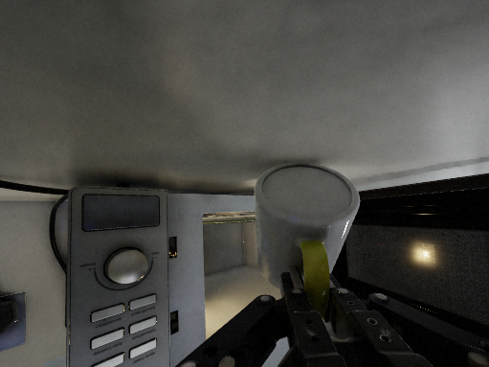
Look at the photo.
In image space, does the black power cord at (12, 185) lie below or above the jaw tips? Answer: In the photo, the black power cord at (12, 185) is above the jaw tips.
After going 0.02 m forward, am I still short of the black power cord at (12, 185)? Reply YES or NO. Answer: YES
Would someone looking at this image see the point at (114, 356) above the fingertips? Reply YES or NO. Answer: NO.
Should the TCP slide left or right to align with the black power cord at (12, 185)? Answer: Confirmed: left.
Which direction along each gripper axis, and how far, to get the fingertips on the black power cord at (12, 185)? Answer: It's 0.274 m left, 0.073 m up and 0.043 m forward.
